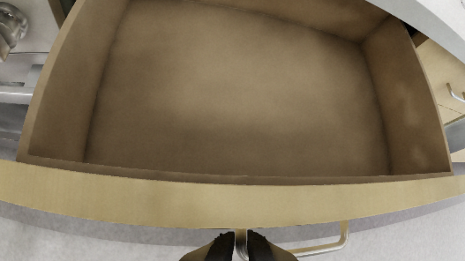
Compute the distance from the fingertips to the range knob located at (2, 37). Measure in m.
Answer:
0.299 m.
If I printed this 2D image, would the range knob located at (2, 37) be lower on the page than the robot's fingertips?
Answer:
No.
